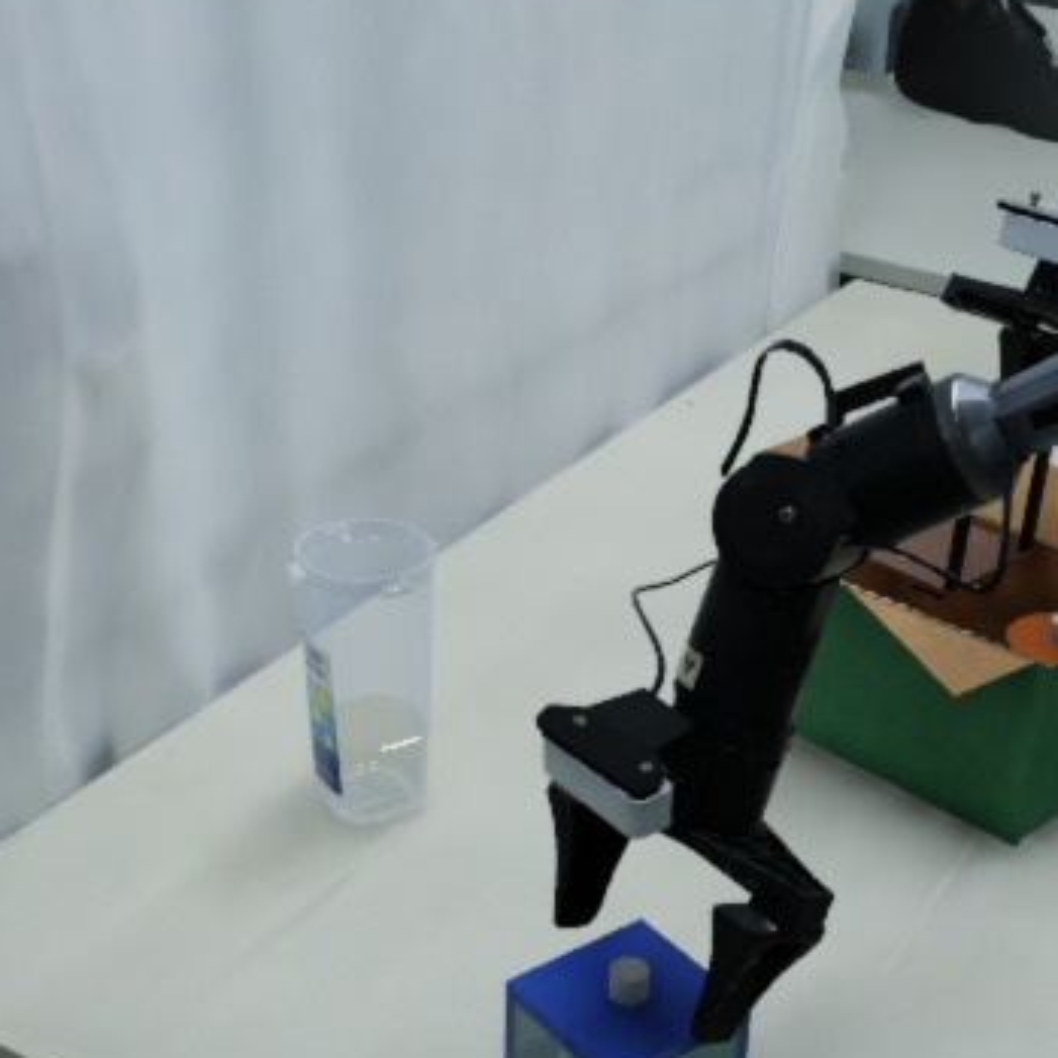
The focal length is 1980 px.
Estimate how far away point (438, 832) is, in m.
1.199
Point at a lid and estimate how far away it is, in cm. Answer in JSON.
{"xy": [616, 1014], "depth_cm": 93.0}
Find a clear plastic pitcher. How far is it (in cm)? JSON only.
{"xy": [383, 595], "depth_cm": 111.2}
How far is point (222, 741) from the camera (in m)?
1.273
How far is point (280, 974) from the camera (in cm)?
107.7
